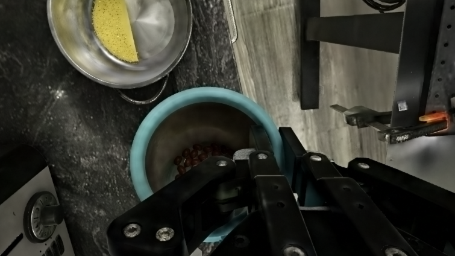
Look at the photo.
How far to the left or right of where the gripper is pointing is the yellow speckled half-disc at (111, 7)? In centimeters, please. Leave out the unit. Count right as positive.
-13.7
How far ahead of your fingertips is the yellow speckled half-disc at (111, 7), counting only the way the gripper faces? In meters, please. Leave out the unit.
0.148
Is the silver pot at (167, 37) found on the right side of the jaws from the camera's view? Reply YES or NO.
NO
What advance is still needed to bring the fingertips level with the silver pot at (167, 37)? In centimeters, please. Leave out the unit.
15.1
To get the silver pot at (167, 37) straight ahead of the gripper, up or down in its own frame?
up
